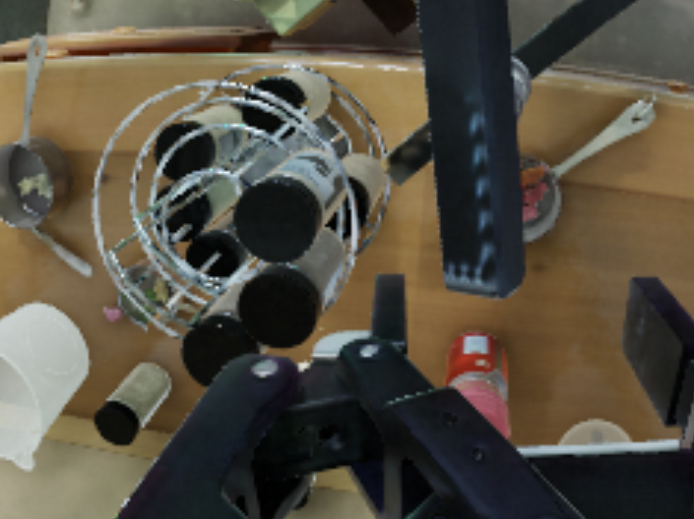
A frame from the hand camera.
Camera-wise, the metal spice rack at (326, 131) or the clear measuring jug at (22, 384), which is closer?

The metal spice rack is closer to the camera.

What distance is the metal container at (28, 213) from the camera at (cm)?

About 63.7 centimetres from the camera.

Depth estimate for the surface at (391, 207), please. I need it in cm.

It's 57.5 centimetres away.

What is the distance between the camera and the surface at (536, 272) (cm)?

Its depth is about 56.9 centimetres.

